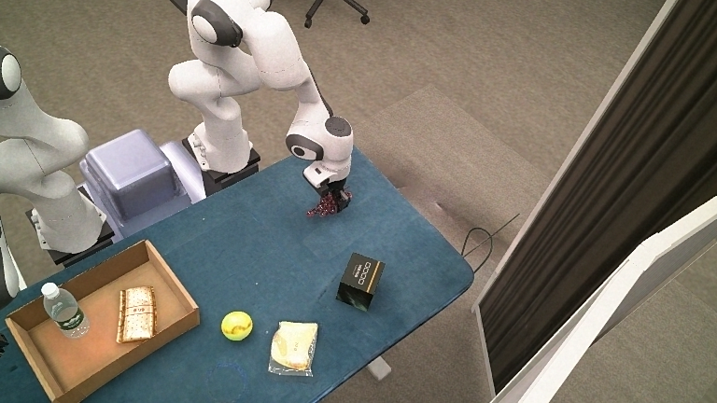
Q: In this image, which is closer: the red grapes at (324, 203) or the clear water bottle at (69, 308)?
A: clear water bottle
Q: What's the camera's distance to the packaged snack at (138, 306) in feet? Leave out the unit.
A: 4.8
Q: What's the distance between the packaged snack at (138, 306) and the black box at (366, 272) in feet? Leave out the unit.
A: 2.0
